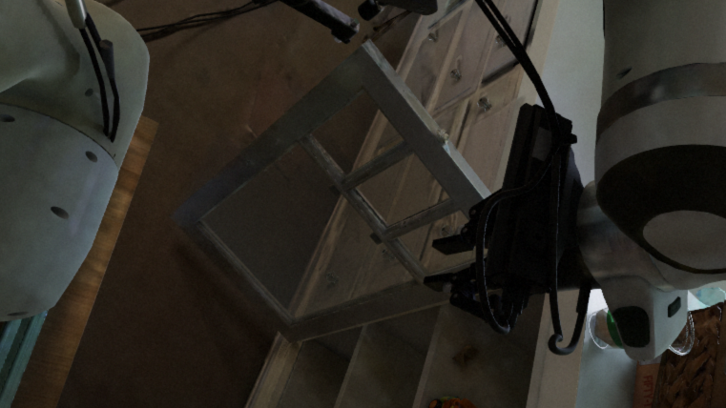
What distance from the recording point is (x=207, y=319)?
1.60 m

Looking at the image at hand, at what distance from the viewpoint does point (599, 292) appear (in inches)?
34.82

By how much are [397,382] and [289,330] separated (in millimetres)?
337

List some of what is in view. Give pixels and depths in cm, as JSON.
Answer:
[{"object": "drawer", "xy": [459, 70], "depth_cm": 188.5}, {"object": "wicker basket", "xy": [691, 405], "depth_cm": 71.6}]

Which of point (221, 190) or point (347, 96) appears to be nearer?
point (347, 96)

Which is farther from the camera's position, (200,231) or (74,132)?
(200,231)

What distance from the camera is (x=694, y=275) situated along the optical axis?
36.7cm

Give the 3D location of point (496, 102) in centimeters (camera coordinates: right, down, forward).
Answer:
(34.7, -26.3, 153.6)

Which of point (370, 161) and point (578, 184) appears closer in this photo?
point (578, 184)

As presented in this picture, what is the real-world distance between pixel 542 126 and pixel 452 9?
82.30 inches

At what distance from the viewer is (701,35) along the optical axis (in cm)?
29.0

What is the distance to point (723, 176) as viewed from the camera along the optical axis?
265 mm

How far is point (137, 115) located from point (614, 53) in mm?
346

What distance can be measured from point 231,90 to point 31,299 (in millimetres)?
1609

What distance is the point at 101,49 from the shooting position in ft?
1.19

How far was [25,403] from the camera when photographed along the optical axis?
69.4cm

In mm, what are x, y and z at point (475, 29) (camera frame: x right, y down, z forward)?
(377, -586, 1994)

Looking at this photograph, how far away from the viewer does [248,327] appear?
167.0 centimetres
